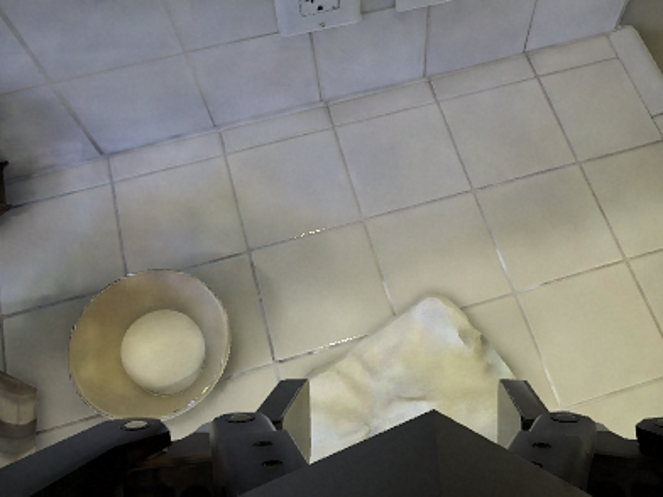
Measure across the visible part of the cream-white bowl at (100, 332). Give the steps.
True size ≈ 12.4 cm
Edge pixels: (68, 344), (230, 344)
Apparent size = 230 − 68 = 162 px
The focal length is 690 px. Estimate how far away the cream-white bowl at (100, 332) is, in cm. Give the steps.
Distance = focal length × true size ÷ apparent size = 690 × 12.4 ÷ 162 = 52.8 cm
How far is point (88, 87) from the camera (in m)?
0.60
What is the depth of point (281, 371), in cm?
59.9
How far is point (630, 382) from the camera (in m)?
0.60
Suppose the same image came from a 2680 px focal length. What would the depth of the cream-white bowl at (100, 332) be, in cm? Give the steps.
Distance = focal length × true size ÷ apparent size = 2680 × 12.4 ÷ 162 = 205.1 cm
